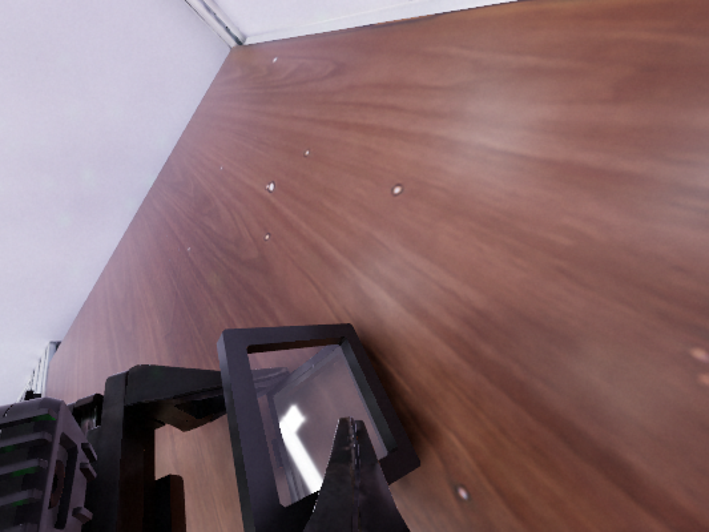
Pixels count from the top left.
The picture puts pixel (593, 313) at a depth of 11.1cm.
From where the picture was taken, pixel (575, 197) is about 12.7cm away.
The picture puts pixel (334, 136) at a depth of 23.1cm.
